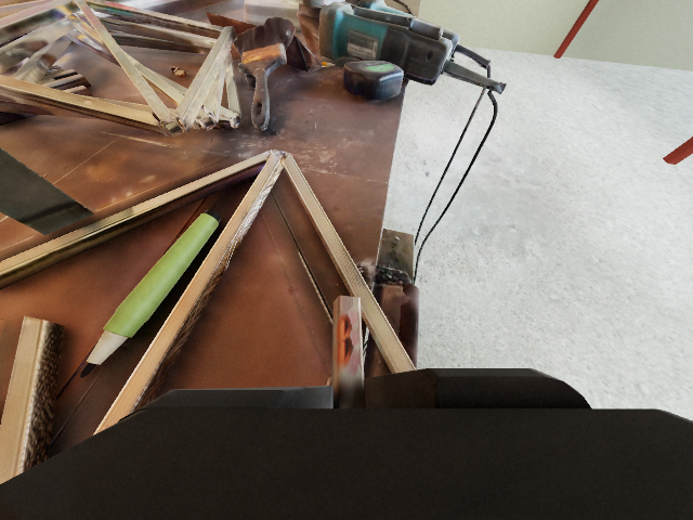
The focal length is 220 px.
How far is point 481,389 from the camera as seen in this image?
2.8 cm

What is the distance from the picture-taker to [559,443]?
2.2 centimetres

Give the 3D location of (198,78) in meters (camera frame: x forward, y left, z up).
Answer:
(0.248, 0.167, 0.205)

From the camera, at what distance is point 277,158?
0.23 m

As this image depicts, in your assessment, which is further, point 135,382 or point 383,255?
point 383,255

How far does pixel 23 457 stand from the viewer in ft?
0.33

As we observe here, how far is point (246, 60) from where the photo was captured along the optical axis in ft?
1.04

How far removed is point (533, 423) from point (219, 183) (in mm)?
250

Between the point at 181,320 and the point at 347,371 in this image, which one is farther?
the point at 181,320

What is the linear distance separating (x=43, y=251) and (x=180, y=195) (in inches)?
3.72

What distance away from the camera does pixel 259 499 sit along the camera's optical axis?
0.70 inches

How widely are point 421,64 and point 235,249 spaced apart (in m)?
0.41

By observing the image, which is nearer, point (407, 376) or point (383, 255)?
point (407, 376)

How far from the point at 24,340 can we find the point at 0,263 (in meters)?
0.07

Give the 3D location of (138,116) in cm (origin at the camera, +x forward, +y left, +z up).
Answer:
(20.3, 19.3, 13.3)

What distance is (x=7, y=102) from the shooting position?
0.780ft

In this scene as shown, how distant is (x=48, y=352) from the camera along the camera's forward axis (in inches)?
5.04
